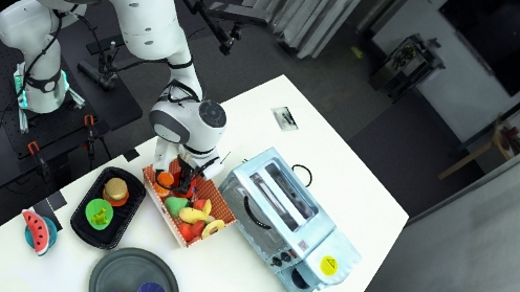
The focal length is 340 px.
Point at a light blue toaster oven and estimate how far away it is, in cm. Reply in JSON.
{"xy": [307, 266], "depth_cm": 90.7}
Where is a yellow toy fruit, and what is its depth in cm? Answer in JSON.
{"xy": [183, 212], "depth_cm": 94.2}
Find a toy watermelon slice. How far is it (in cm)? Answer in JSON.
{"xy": [42, 244], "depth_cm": 69.6}
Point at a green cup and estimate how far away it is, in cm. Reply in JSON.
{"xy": [90, 212], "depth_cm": 83.1}
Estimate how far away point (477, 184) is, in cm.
209.2
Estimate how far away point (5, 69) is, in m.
0.855
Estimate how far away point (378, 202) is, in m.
1.492
